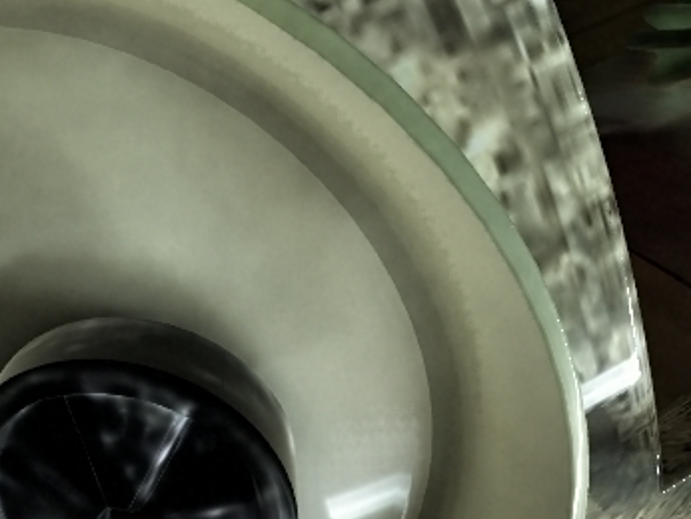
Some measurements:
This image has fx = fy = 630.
From this vantage point, how far off is the surface at x=20, y=376?
Approx. 127 mm.
How far does the camera sit from the black sink stopper at x=70, y=438?
Approx. 141 mm.
How far into the scene is the surface at x=356, y=166, counting from the camera?
Approx. 134 mm.
Which of these two is further from the camera: the surface at x=68, y=252, the surface at x=142, y=14?
The surface at x=68, y=252.
Along the viewing direction, how far away is the surface at x=272, y=312?
Approx. 151 mm.
300 mm — is the surface at x=30, y=224 closer than that to the camera? Write 1 for yes and 0 for no.
1
